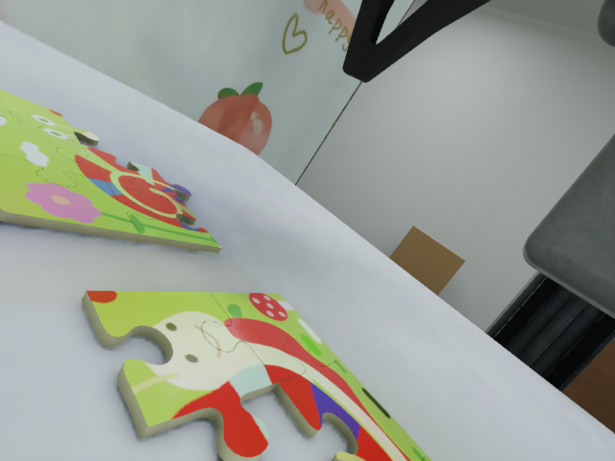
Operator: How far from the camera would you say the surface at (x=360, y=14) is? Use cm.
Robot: 14.9cm
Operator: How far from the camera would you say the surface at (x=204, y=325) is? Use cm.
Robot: 7.3cm
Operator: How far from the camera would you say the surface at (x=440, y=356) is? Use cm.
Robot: 16.2cm
